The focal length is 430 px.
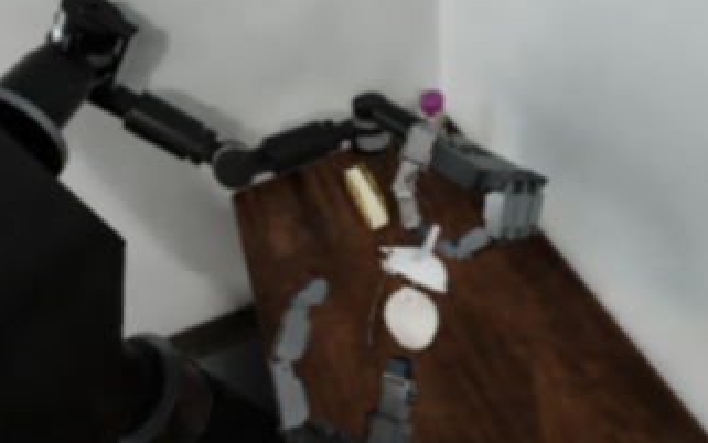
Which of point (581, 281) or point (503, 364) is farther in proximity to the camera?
point (581, 281)

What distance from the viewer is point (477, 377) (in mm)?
850

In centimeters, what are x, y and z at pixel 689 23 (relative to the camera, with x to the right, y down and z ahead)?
(32.7, -20.9, 47.2)

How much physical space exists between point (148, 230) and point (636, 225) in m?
1.090

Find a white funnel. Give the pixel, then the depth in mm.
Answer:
(422, 265), 597 mm

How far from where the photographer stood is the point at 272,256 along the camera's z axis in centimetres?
101.1

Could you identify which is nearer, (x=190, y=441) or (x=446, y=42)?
(x=190, y=441)

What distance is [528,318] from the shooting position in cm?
89.0

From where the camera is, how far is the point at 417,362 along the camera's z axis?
0.871 metres

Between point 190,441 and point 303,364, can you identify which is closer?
point 190,441

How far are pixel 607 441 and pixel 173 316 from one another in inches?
52.42

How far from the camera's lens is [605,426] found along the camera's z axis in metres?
0.803

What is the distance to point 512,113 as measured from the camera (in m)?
0.874

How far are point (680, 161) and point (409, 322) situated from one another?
0.437 meters

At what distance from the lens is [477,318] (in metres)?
0.899

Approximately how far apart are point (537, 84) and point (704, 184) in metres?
0.281

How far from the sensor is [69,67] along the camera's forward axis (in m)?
0.516

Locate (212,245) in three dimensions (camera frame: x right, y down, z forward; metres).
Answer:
(-0.472, 0.064, 1.335)
